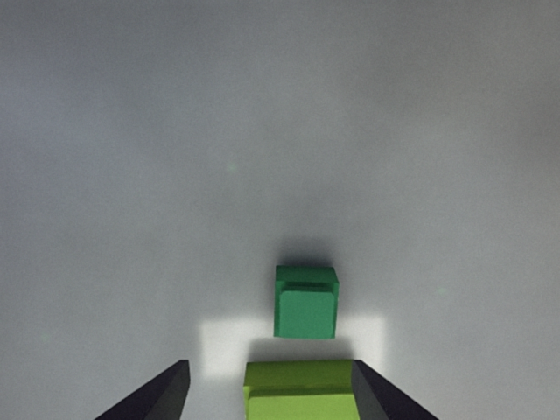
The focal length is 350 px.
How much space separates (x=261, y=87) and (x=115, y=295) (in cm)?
13.8

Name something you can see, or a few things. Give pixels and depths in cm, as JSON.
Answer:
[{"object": "small green toy brick", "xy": [307, 291], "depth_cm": 16.5}]

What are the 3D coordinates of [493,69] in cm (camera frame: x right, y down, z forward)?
(10.1, -6.6, 16.3)

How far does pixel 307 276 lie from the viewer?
0.573 feet

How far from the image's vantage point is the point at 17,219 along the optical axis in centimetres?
18.2

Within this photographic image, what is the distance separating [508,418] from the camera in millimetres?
216

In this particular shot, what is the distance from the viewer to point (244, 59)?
0.162 meters

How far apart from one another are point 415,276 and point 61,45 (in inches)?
8.29

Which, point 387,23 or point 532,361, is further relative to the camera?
point 532,361

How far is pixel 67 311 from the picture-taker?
196mm

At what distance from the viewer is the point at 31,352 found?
0.665ft

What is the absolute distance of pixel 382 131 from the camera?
0.171m

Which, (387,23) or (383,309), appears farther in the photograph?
(383,309)

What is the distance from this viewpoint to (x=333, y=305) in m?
0.167

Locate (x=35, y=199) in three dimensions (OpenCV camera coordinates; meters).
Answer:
(-0.127, -0.005, 0.179)

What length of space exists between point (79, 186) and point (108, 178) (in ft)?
0.053

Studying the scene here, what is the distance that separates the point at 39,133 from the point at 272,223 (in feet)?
0.405

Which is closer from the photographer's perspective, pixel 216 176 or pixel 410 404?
pixel 410 404
